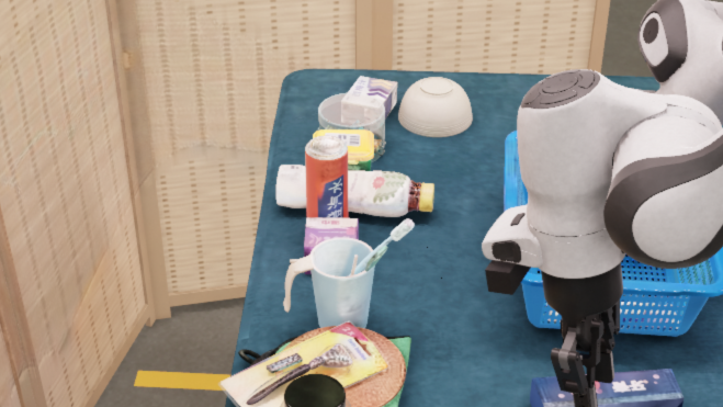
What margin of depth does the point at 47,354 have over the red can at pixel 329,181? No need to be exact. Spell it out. Sixty-four centimetres.
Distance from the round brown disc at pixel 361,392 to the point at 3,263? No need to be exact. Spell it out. Eighty-eight centimetres.
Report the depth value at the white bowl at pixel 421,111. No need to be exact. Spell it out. One hundred eighty-eight centimetres.
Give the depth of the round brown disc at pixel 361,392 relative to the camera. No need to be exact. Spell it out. One hundred thirty-nine centimetres.
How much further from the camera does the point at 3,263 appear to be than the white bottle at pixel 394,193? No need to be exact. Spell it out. Thirty-five centimetres.
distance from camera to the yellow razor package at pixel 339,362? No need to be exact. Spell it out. One hundred forty centimetres.
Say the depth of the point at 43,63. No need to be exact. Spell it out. Two hundred seven centimetres.
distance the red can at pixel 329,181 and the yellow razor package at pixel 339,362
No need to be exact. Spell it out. Twenty-nine centimetres.
